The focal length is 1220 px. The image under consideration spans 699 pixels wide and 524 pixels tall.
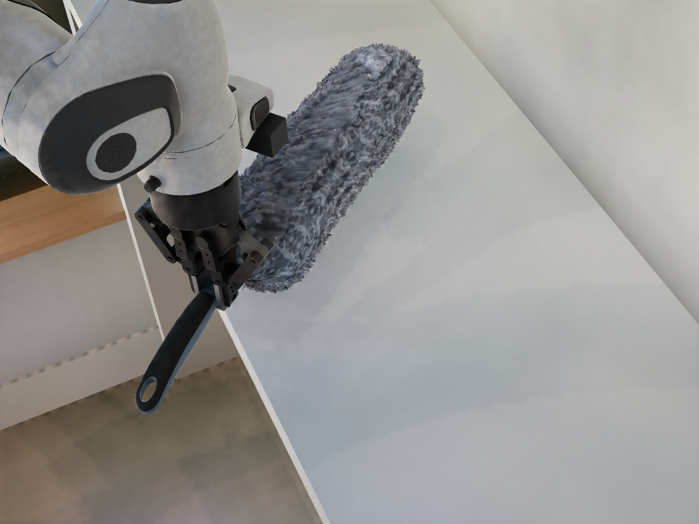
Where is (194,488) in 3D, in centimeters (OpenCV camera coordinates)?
(-26.4, 38.6, 208.7)

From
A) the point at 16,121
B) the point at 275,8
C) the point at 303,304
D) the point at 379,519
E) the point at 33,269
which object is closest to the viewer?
the point at 16,121

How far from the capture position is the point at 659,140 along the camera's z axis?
43.37 inches

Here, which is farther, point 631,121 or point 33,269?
point 33,269

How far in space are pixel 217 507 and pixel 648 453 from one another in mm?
1130

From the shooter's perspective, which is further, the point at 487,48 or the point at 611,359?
the point at 487,48

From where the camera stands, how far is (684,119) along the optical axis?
1.050 meters

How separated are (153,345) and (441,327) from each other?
1126mm

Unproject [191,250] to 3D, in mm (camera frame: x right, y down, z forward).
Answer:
(-137, -10, 1064)

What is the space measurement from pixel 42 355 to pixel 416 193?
1.045 metres

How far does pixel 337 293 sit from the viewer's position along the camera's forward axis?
1.209 metres

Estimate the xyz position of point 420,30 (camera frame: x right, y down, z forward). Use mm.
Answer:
(86, -278, 1468)

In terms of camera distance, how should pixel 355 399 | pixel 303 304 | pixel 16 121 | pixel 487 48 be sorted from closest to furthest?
1. pixel 16 121
2. pixel 355 399
3. pixel 303 304
4. pixel 487 48

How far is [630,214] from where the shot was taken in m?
1.207

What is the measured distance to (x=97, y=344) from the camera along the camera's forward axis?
7.063 ft

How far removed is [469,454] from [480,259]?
0.748 feet

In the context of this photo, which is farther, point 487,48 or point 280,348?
point 487,48

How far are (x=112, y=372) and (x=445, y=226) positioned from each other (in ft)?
3.649

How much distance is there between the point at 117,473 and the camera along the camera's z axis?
211.5 cm

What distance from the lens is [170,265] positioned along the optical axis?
2.022m

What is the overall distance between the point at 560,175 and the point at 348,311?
0.283 metres

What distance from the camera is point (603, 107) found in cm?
118.0

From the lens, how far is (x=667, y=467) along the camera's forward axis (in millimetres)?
1059
